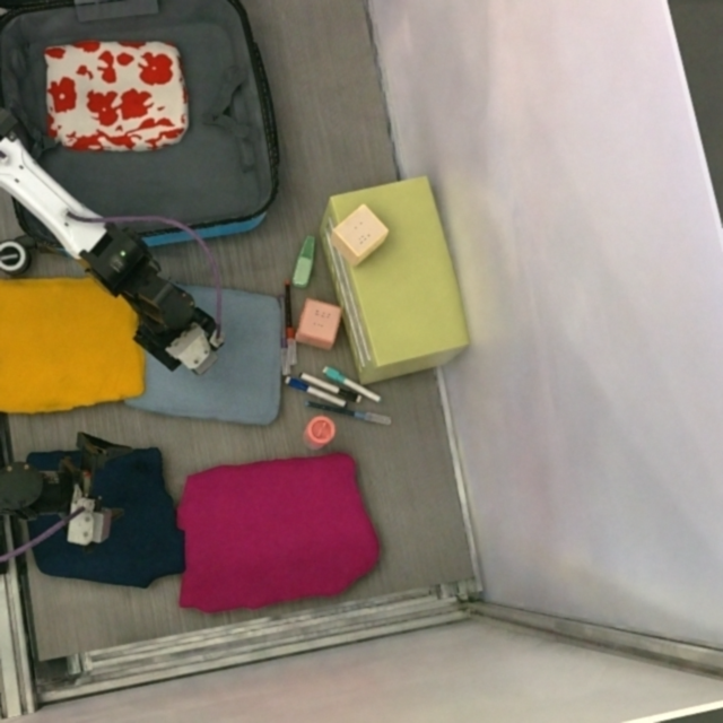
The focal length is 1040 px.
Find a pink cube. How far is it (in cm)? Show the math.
Position in the image: (314, 325)
Edges: (300, 319), (337, 329)
Size in pixels = √((337 − 300)² + (329 − 319)²) = 38 px
Actual size ≈ 6.3 cm
Depth = focal length × actual size / size in pixels = 1040 × 6.3 / 38 = 172.4 cm
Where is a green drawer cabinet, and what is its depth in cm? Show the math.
Position in the image: (392, 303)
Edges: (369, 187), (419, 370)
Size in pixels = √((419 − 369)² + (370 − 187)²) = 190 px
Actual size ≈ 30.9 cm
Depth = focal length × actual size / size in pixels = 1040 × 30.9 / 190 = 169.1 cm
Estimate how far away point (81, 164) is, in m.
1.760
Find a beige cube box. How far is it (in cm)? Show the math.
Position in the image: (366, 238)
Edges: (340, 252), (377, 218)
Size in pixels = √((377 − 340)² + (252 − 218)²) = 50 px
Actual size ≈ 8.0 cm
Depth = focal length × actual size / size in pixels = 1040 × 8.0 / 50 = 166.4 cm
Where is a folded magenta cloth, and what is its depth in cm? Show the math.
Position in the image: (269, 556)
Edges: (185, 542), (371, 523)
Size in pixels = √((371 − 185)² + (542 − 523)²) = 187 px
Actual size ≈ 30.0 cm
Depth = focal length × actual size / size in pixels = 1040 × 30.0 / 187 = 166.8 cm
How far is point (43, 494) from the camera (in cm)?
137.2
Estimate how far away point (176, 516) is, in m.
1.695
